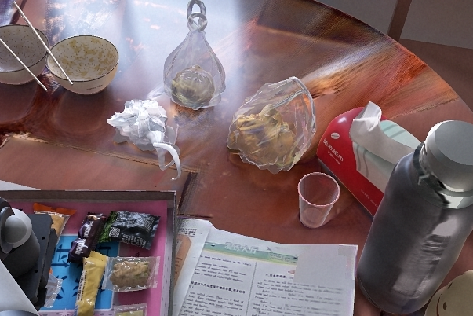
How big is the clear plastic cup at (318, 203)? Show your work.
Physical size ≈ 8.3 cm
Endpoints: (318, 172), (318, 226)
Size in pixels = 226 - 172 = 54 px
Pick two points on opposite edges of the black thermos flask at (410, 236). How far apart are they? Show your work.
Physical size ≈ 11.2 cm
Endpoints: (373, 218), (456, 260)
Size in pixels = sqrt((456 - 373)^2 + (260 - 218)^2) = 93 px
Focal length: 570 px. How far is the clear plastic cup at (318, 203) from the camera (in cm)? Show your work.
Depth = focal length * physical size / size in pixels = 570 * 8.3 / 54 = 87.6 cm
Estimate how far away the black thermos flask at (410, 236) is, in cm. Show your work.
Depth = focal length * physical size / size in pixels = 570 * 11.2 / 93 = 68.6 cm
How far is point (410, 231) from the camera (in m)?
0.655
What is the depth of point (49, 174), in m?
0.885
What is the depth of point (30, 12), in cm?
111.6
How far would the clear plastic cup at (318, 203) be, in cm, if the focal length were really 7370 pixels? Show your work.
Depth = focal length * physical size / size in pixels = 7370 * 8.3 / 54 = 1132.8 cm
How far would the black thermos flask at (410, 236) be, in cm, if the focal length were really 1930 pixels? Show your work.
Depth = focal length * physical size / size in pixels = 1930 * 11.2 / 93 = 232.4 cm
